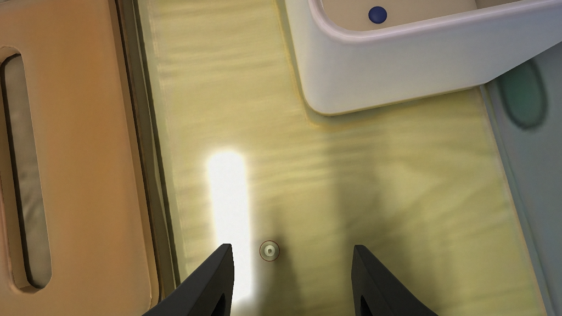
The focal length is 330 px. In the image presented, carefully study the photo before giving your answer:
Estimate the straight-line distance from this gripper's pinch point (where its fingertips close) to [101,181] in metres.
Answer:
0.105

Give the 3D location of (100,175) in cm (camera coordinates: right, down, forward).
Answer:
(-8.7, 0.9, 15.8)

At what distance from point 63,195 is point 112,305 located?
0.189 ft

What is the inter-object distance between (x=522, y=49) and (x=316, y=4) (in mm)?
96

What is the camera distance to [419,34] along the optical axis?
0.323 ft

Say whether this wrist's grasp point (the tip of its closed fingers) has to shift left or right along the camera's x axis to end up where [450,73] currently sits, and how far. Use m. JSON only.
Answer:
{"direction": "right", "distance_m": 0.072}

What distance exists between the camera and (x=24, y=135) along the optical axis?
0.175 metres

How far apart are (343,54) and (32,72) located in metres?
0.161

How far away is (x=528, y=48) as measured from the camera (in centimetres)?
13.4

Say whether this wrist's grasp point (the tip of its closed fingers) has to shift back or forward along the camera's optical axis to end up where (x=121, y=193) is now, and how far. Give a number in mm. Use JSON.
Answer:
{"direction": "forward", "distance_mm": 49}

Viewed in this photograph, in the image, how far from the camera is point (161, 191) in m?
0.182

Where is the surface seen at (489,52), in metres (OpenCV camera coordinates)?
(0.082, -0.042, 0.129)

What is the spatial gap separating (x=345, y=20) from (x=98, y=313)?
199 mm

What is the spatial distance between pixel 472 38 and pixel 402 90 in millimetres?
49

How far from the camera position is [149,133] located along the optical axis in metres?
0.181

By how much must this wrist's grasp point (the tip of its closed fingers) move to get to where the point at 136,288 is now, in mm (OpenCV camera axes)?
(-70, 27, 42)

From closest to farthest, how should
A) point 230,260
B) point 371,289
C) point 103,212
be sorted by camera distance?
1. point 371,289
2. point 230,260
3. point 103,212

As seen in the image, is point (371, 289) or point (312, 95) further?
point (312, 95)

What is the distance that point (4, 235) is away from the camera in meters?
0.157

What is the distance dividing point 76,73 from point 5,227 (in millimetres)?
82

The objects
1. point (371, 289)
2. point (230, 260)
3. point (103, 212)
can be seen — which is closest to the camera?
point (371, 289)

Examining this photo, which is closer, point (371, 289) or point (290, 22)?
point (371, 289)

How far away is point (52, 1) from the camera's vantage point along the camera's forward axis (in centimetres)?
17.2

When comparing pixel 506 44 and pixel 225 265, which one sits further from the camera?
pixel 506 44

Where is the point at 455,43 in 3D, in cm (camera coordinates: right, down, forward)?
(6.0, -3.9, 11.2)

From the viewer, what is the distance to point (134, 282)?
15.0 cm

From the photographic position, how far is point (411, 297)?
0.072 m
